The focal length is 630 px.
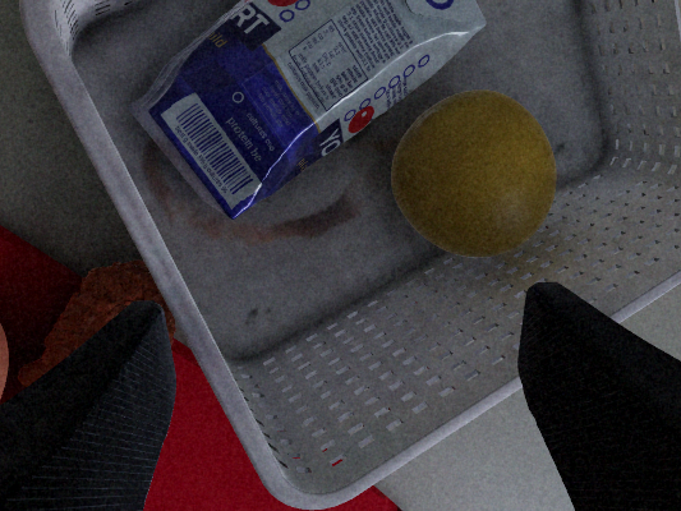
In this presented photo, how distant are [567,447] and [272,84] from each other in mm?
121

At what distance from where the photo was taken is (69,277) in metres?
0.211

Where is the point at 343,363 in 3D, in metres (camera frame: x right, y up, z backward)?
(0.001, -0.038, -0.221)

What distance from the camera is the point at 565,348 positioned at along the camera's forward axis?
0.346 feet

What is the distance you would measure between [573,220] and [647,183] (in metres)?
0.037

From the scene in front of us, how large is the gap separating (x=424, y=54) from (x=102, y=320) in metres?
0.129

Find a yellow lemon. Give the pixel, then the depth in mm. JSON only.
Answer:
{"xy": [491, 161], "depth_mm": 203}

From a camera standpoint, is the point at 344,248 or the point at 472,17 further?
the point at 344,248

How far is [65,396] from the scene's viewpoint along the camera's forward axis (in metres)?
0.090

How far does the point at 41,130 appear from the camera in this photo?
7.97 inches

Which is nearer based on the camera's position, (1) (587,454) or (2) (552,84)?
(1) (587,454)

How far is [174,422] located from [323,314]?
0.069 meters

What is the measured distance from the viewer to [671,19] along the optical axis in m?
0.235

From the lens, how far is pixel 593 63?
27.7cm

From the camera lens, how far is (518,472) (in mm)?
317

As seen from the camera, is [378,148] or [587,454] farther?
[378,148]

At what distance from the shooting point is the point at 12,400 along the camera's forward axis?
8.9 centimetres

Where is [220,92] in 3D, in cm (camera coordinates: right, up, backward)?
(-3.3, 4.4, -17.3)
